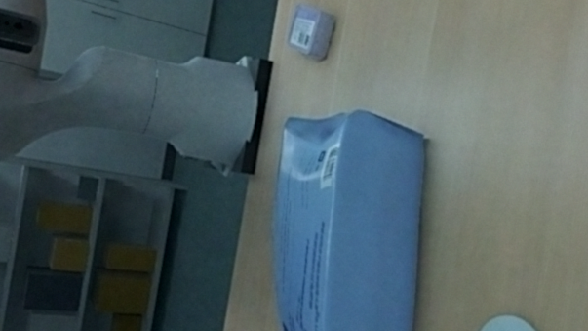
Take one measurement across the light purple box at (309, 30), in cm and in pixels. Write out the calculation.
Physical size ≈ 5.4 cm
Opposite edges: (304, 52), (316, 8)
Size in pixels = sqrt((316 - 304)^2 + (52 - 8)^2) = 46 px
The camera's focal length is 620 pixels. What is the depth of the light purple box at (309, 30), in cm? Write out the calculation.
Depth = focal length * physical size / size in pixels = 620 * 5.4 / 46 = 72.8 cm
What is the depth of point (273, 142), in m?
0.88
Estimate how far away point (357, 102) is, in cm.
68.3
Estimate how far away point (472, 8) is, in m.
0.53
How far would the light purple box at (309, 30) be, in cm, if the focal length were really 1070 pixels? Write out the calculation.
Depth = focal length * physical size / size in pixels = 1070 * 5.4 / 46 = 125.6 cm
